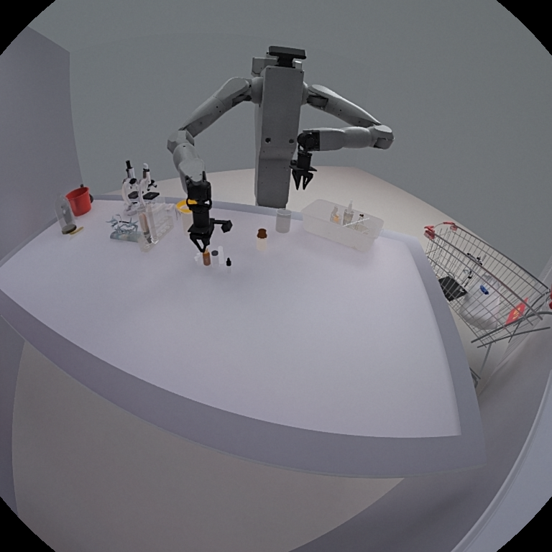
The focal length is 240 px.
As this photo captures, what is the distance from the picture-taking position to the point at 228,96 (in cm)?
92.3

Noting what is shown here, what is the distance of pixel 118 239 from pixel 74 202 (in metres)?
0.609

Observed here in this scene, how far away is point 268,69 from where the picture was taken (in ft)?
2.738

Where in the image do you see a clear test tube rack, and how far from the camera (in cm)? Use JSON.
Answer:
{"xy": [143, 247], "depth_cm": 90.7}

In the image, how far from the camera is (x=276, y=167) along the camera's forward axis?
1.227m

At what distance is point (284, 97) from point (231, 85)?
0.884 feet

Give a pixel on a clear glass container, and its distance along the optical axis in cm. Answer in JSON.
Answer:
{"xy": [62, 204], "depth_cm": 93.8}

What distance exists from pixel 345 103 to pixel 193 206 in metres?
0.924

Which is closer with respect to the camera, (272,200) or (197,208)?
(197,208)

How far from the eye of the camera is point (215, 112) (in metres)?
0.937

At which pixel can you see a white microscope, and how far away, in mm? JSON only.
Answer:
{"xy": [129, 204], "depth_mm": 1172}

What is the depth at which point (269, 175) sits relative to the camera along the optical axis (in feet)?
4.109

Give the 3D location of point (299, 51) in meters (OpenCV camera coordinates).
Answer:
(0.107, -1.028, 0.774)

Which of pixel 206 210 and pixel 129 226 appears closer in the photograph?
pixel 206 210

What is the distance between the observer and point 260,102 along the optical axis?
1.017 m

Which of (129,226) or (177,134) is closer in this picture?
(177,134)

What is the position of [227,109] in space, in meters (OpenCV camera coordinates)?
(-0.237, -0.812, 0.980)

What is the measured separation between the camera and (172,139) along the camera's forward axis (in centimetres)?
85.8

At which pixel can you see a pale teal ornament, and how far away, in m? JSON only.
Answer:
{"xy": [125, 236], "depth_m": 0.979}

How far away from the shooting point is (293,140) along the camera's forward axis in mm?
1093

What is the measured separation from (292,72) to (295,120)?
0.253m

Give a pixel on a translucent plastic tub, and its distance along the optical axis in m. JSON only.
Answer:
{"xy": [313, 222], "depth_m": 1.077}
